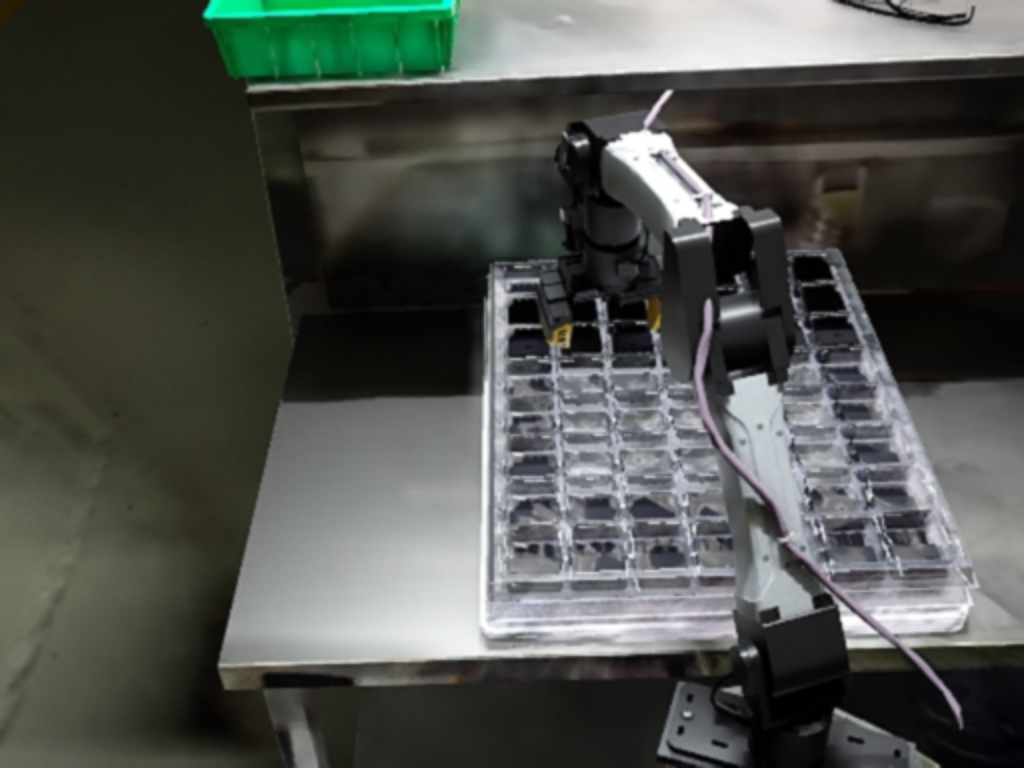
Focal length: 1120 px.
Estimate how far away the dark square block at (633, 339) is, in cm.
128.4
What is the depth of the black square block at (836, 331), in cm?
127.6
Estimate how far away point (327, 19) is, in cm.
106.8
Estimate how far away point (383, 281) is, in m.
1.50
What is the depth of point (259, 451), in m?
2.50
